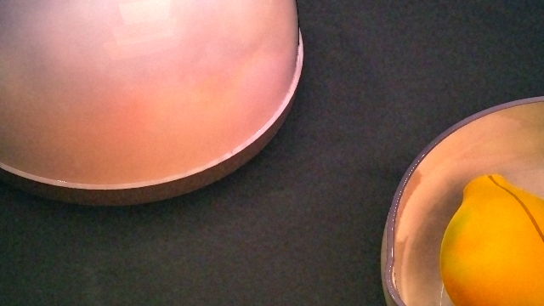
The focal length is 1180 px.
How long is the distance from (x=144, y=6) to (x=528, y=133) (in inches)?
4.79

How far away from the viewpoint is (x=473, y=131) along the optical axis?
0.35 m

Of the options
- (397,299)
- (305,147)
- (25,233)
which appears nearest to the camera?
(397,299)

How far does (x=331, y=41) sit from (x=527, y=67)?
69 millimetres

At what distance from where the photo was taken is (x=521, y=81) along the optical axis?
16.03 inches

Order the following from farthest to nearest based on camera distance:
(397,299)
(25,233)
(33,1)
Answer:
(25,233) > (33,1) > (397,299)

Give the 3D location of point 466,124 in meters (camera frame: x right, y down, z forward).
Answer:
(0.057, -0.008, 0.345)

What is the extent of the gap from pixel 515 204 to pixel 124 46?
11.7cm

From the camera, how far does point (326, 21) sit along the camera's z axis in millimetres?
427

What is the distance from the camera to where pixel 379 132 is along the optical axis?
390 mm

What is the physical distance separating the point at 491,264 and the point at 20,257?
0.14 meters

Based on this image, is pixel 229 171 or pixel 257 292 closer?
pixel 257 292

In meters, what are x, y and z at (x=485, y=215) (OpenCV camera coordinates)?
(0.057, 0.017, 0.316)

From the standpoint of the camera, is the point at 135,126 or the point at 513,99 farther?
the point at 513,99

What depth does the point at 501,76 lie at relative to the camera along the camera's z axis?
408 millimetres

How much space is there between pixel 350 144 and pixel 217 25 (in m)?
0.07

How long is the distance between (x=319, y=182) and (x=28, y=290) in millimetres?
96

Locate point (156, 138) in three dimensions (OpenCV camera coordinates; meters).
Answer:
(-0.034, -0.004, 0.347)

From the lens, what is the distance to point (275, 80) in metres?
0.37

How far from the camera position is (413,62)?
413mm

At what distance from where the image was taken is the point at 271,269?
353 mm

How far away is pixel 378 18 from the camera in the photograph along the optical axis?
42.8 cm
